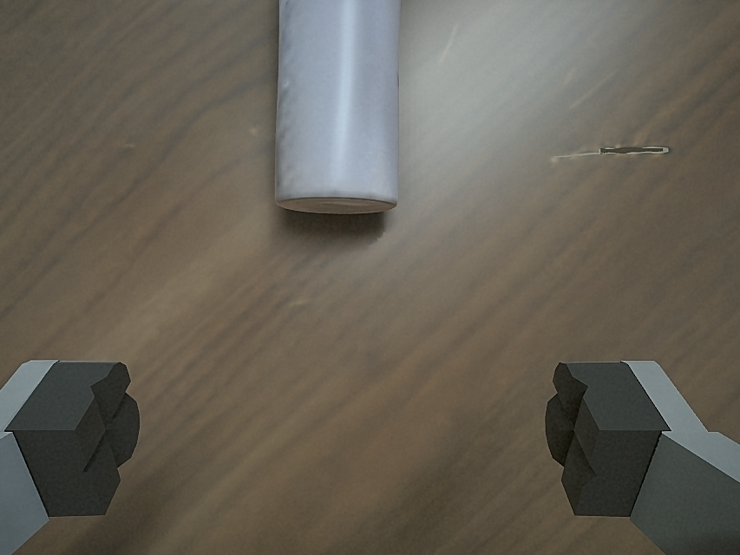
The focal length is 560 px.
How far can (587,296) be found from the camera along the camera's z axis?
0.176 meters

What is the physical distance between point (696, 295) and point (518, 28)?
0.100 m

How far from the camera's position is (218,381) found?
0.173 meters

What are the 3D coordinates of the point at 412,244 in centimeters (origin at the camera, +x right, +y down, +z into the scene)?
(1.3, -1.0, 17.5)

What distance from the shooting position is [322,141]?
14.6cm

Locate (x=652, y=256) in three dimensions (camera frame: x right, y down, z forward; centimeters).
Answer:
(8.8, -0.7, 17.6)

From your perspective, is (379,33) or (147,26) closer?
(379,33)

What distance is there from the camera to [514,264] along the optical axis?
0.576 ft

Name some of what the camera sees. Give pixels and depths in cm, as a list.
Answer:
- pale cylinder (319, 71): 14.7 cm

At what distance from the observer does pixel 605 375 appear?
86mm

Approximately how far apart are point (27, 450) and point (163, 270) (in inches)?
4.03

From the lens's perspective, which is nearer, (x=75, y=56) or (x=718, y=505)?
(x=718, y=505)

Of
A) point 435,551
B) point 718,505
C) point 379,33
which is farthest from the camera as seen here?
point 435,551

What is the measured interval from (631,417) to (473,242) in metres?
0.102

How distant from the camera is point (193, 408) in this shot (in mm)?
173

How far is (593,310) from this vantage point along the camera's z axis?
0.175 metres

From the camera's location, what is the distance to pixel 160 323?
17.3cm

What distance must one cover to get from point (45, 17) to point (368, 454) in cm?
17.0
